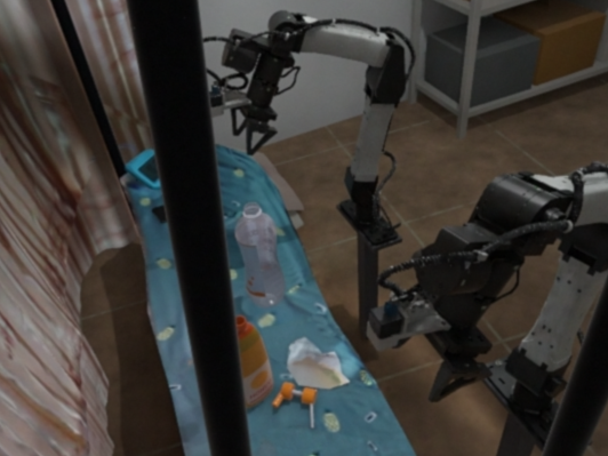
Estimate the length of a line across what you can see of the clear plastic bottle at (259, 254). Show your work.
Real span: about 7.1 cm
Edges: (243, 257), (276, 252)
Span in the image = sqrt((276 - 243)^2 + (257 - 252)^2) = 33 px
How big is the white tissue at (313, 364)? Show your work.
Real span: about 10.1 cm
Edges: (292, 375), (335, 354)
Span in the image = sqrt((335 - 292)^2 + (375 - 354)^2) = 48 px
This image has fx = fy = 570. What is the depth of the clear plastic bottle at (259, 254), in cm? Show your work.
Distance = focal length * real span / span in the image = 570 * 7.1 / 33 = 122.6 cm
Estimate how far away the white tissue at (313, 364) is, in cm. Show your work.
Distance = focal length * real span / span in the image = 570 * 10.1 / 48 = 119.9 cm
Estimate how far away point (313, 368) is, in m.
1.17
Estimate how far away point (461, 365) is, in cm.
66.5
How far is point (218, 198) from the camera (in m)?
0.32
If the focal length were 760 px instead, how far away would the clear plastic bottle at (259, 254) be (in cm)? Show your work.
Distance = focal length * real span / span in the image = 760 * 7.1 / 33 = 163.5 cm
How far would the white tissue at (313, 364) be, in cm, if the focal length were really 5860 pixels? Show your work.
Distance = focal length * real span / span in the image = 5860 * 10.1 / 48 = 1233.0 cm
